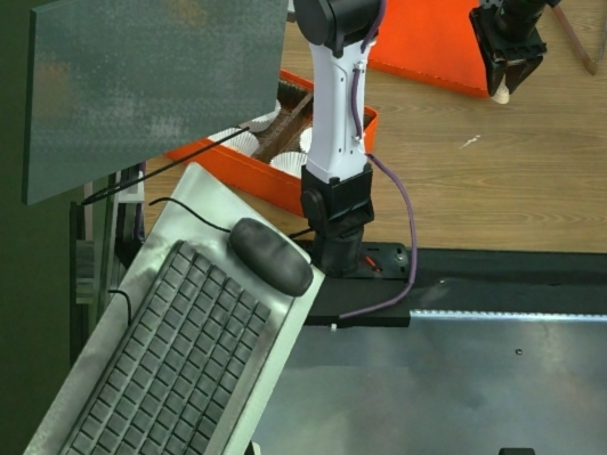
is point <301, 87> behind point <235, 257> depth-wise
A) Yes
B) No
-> A) Yes
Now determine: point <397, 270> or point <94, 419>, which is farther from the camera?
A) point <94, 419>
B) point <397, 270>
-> B) point <397, 270>
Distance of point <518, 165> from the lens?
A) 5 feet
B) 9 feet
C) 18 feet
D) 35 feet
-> B) 9 feet
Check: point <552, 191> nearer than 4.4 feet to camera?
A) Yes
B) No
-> B) No
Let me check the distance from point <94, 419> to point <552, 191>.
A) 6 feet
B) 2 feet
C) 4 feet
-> C) 4 feet
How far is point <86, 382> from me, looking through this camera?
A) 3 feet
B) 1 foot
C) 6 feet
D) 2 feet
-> C) 6 feet
